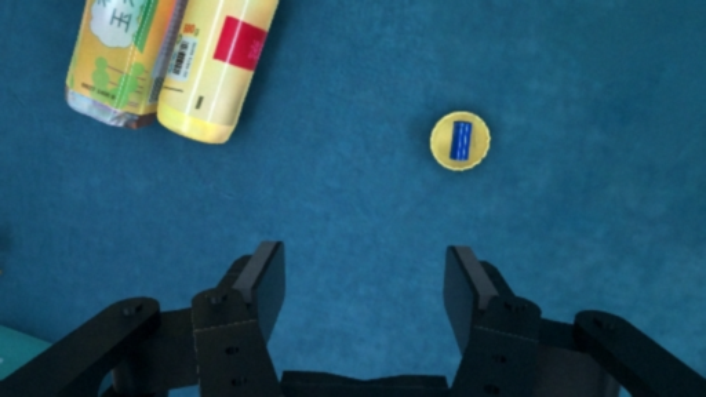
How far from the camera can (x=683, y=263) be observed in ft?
1.327

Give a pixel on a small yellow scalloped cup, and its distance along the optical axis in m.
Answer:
(481, 134), 0.370 m

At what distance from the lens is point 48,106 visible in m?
0.389

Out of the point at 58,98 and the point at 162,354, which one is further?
the point at 58,98

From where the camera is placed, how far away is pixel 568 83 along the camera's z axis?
367 millimetres

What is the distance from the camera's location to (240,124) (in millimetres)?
387

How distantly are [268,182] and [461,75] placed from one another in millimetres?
185

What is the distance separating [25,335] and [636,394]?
0.531 m

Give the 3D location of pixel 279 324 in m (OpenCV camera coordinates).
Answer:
(-0.071, 0.121, 0.438)

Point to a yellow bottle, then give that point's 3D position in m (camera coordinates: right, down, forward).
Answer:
[217,94], at (-0.098, -0.075, 0.329)

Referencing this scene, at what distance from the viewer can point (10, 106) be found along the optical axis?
390 millimetres

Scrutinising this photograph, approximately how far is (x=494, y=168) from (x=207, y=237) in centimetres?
26.1

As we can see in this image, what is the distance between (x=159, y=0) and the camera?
31.1 centimetres

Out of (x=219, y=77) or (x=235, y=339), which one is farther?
(x=219, y=77)

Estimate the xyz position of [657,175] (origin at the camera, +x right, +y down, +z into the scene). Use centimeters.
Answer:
(25.5, -1.9, 38.4)

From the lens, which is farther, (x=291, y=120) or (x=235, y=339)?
(x=291, y=120)

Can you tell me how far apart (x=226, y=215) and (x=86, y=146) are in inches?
5.27

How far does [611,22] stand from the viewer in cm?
35.3

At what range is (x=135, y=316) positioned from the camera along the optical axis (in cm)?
10.2
